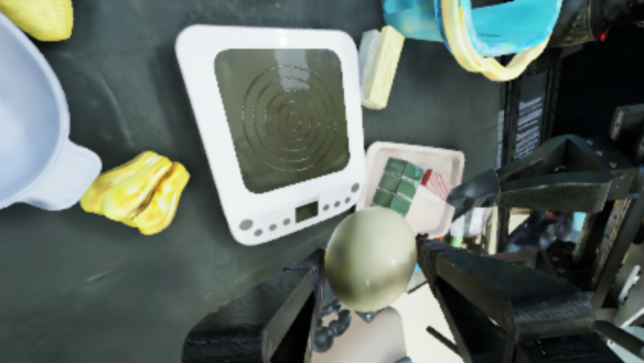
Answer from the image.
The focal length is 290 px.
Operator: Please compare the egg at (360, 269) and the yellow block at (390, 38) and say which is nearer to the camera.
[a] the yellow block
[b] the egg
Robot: b
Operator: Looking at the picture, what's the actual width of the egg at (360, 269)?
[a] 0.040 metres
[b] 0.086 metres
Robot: a
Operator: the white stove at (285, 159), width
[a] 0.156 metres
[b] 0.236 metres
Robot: a
